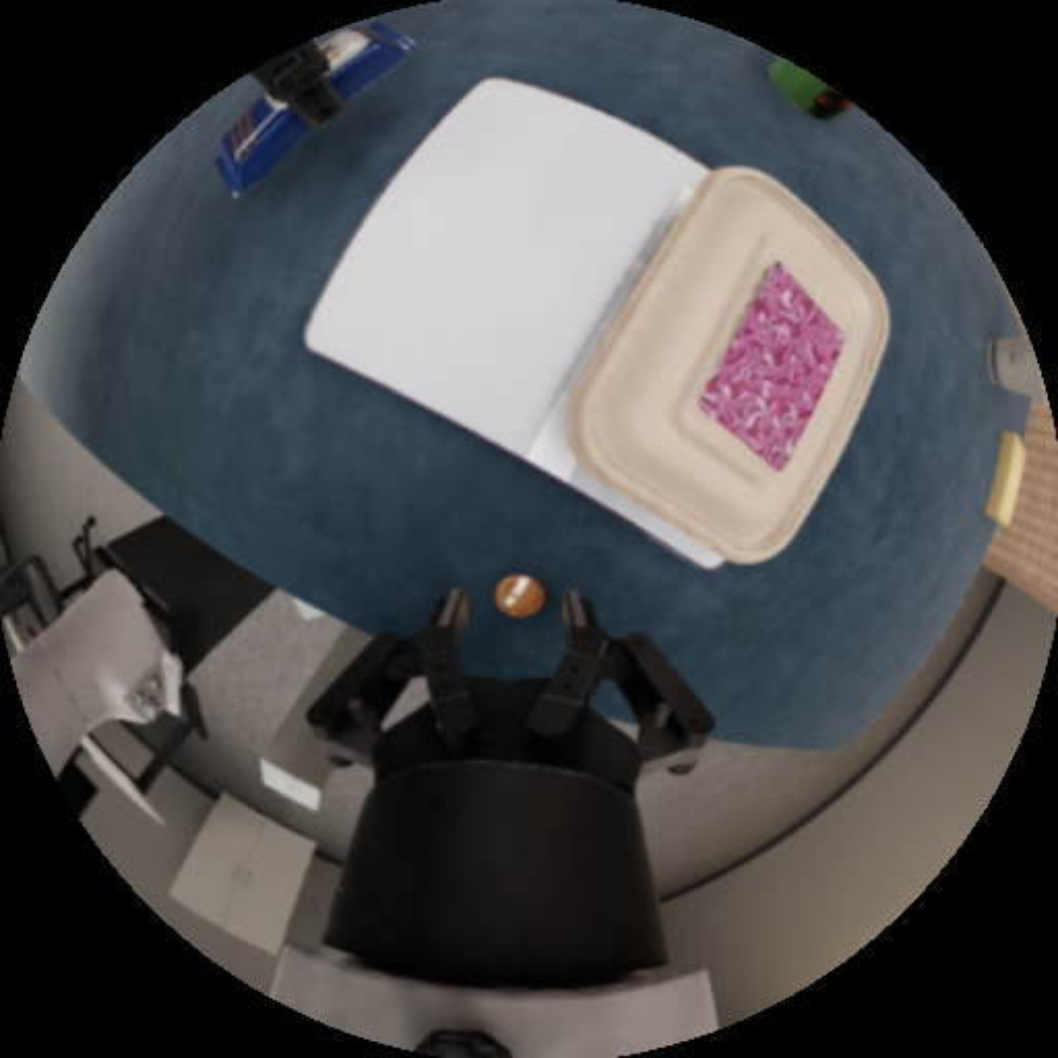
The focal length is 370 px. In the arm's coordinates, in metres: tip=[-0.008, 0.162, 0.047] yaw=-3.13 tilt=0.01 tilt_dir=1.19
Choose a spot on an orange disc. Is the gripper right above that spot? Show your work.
Orange disc: pixel (523, 600)
Where the gripper would land: (516, 584)
Offset right in the image ~ 0.005 m
Offset up in the image ~ -0.011 m
Image right, in the arm's axes = (cos(yaw), sin(yaw)) = (cos(-3.13), sin(-3.13)) = (-1.000, -0.012)
Image up, in the arm's axes = (-sin(yaw), cos(yaw)) = (0.012, -1.000)
Move = offset right * image right + offset up * image up = 0.005 * (-1.000, -0.012) + (-0.011) * (0.012, -1.000) = (-0.005, 0.011) m
Target = tip + move = (-0.008, 0.162) + (-0.005, 0.011) = (-0.013, 0.173) m
Length of the move = sqrt((-0.005)**2 + 0.011**2) = 0.012 m
Lined up (within 0.02 m)? 0.012 < 0.02, so yes
